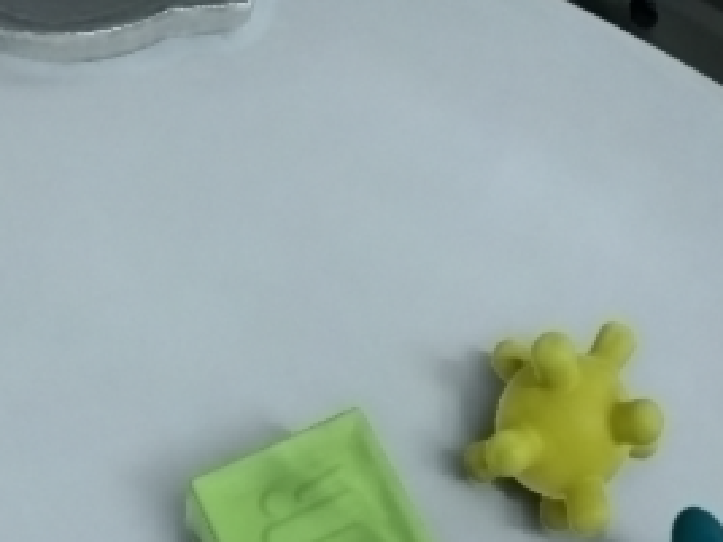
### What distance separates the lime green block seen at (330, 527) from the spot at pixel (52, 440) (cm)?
10.9 cm

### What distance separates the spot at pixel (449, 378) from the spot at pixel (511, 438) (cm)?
5.9 cm

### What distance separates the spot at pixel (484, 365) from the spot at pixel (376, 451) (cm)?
9.8 cm

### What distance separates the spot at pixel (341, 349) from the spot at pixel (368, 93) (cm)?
13.5 cm

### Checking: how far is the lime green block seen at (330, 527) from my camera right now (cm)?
19.8 cm

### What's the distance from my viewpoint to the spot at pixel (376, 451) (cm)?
21.2 cm

